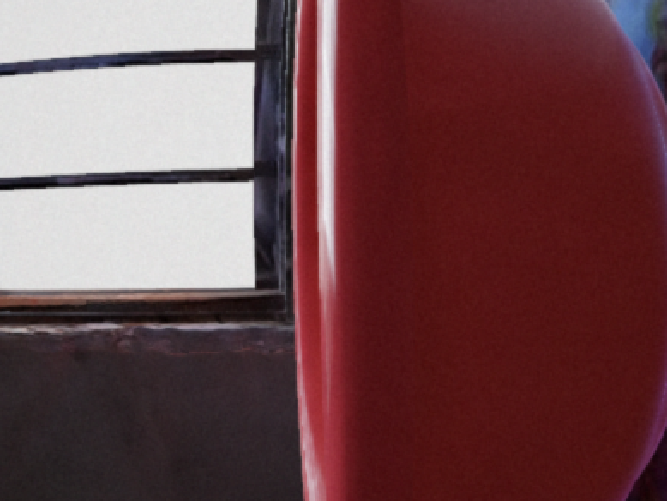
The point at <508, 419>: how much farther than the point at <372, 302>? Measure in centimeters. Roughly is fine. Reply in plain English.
The depth offset of the point at <508, 419> relative to the point at <372, 302> is 3 centimetres.
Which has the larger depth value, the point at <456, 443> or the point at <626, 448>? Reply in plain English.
Of the point at <456, 443> and the point at <626, 448>, the camera is farther from the point at <626, 448>.
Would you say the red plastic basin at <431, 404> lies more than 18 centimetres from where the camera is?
no
